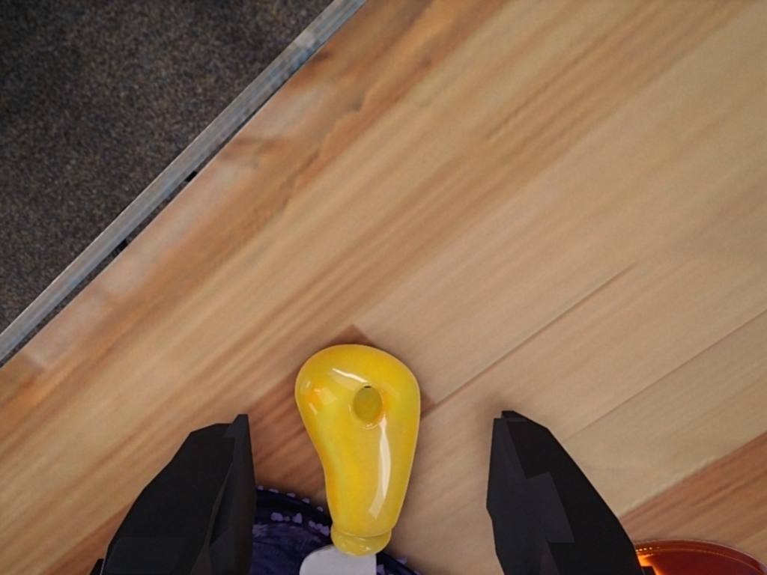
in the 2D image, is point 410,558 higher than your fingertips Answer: No
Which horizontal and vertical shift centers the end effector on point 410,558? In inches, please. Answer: Right 0.4 inches and down 1.9 inches
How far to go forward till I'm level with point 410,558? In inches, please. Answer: 0.6 inches
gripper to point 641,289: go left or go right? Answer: Right
